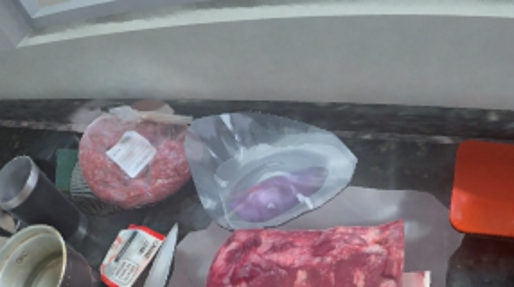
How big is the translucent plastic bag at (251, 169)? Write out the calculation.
Actual size ~ 24.3 cm
Edges: (194, 179), (352, 153)
Size in pixels = sqrt((352 - 194)**2 + (179 - 153)**2) = 160 px
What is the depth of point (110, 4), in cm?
70.8
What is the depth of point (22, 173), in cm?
65.5
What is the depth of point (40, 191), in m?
0.612
